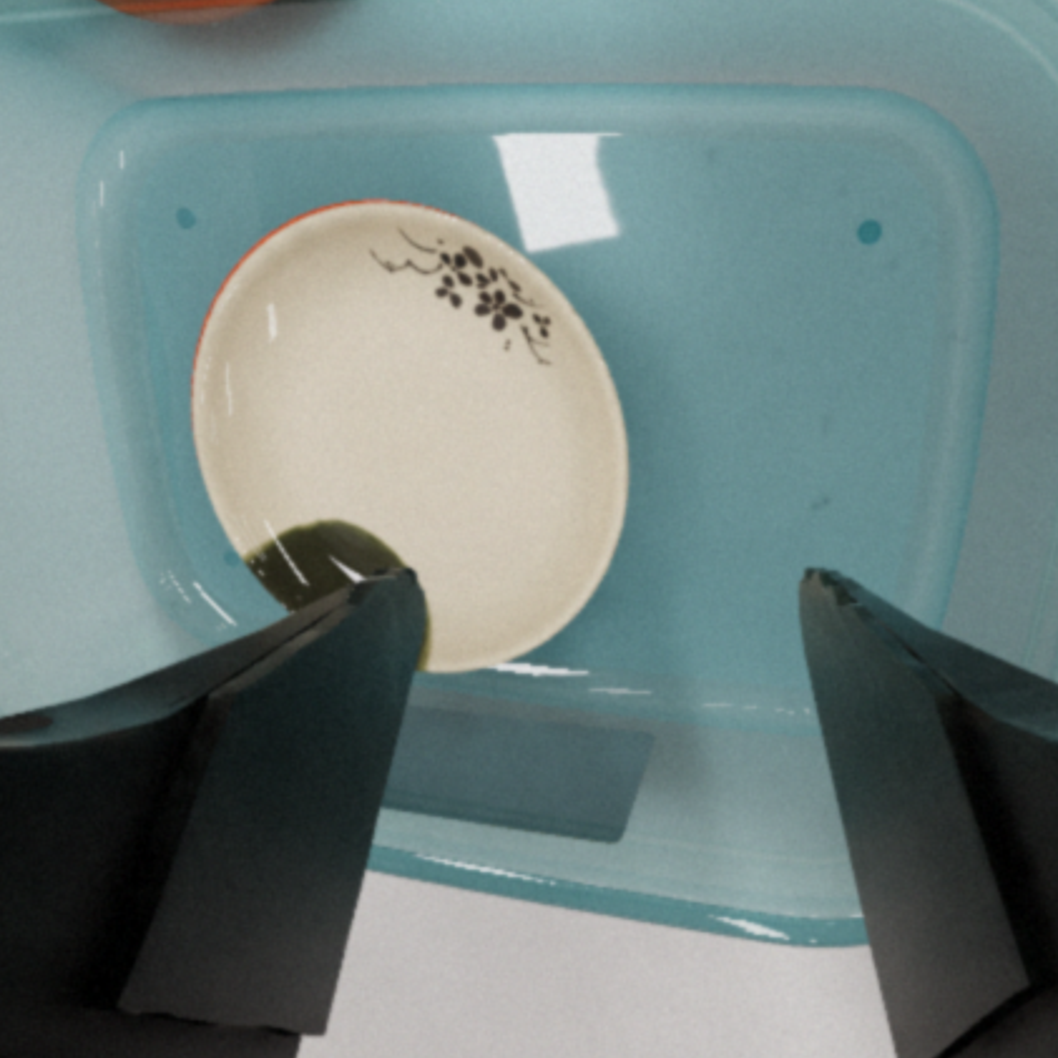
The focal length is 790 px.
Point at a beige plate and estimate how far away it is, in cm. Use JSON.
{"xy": [393, 393], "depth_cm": 25.5}
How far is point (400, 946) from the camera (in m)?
0.364
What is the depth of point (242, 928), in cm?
8.8
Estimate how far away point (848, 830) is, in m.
0.121
